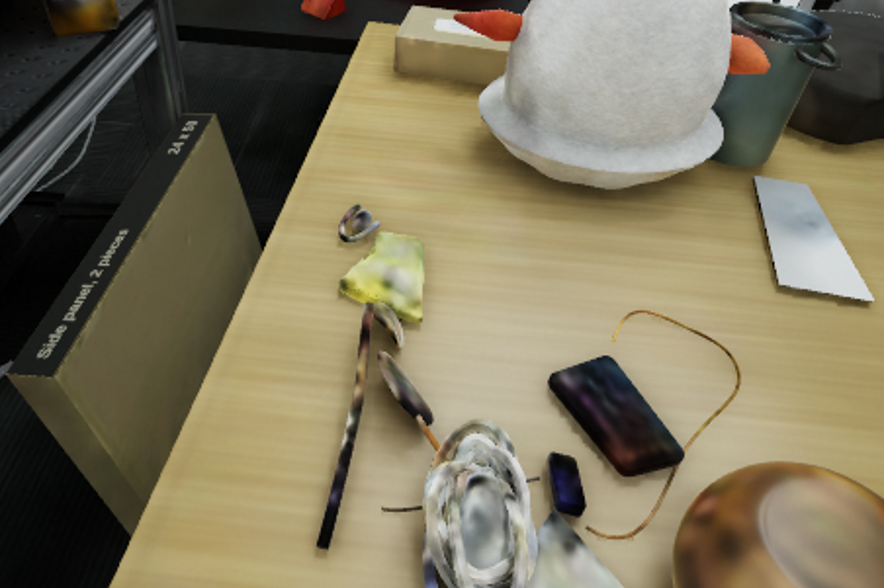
camera-to-phone distance	16.4 inches.
the phone estimated length	3.1 inches.
